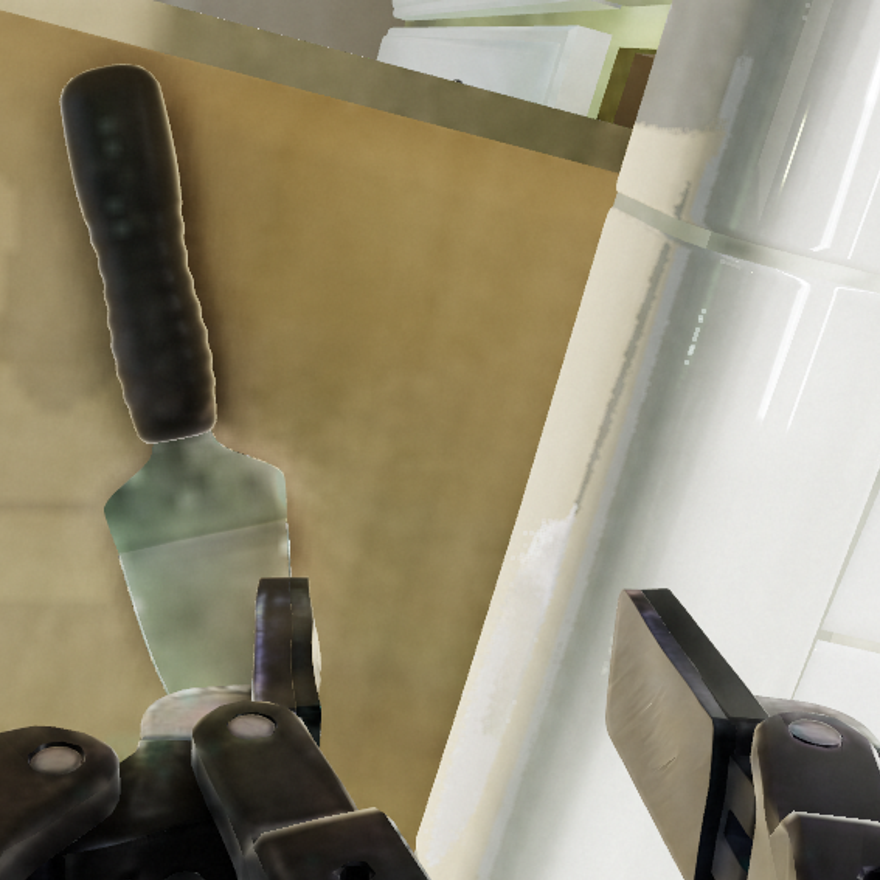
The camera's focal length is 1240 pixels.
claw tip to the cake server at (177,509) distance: 9.1 in
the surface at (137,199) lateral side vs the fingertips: left
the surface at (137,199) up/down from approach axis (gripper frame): up 1.6 in
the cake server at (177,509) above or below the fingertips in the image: above
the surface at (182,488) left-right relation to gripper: left
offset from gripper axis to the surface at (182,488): left 2.1 in / down 2.0 in
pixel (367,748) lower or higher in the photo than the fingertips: lower
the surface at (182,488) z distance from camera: 15.5 in
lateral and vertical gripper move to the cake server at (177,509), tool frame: left 2.2 in / down 2.3 in
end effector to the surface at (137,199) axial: 7.5 in
